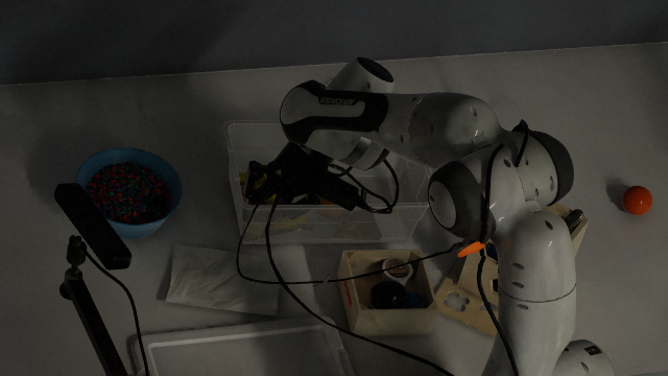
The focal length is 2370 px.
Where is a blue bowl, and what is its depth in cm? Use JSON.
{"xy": [130, 232], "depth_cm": 381.1}
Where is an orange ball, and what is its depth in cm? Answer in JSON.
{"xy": [637, 198], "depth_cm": 405.6}
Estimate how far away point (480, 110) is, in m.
3.357
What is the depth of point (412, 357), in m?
3.696
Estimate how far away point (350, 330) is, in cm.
379.3
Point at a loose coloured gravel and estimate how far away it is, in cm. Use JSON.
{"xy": [119, 215], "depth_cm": 383.2}
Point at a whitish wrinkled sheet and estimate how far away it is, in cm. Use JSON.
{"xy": [192, 265], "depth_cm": 382.3}
